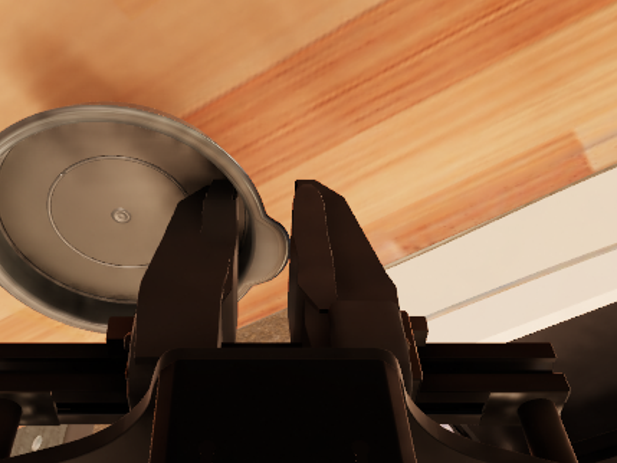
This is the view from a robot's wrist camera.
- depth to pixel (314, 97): 0.178 m
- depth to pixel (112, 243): 0.160 m
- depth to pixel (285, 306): 0.231 m
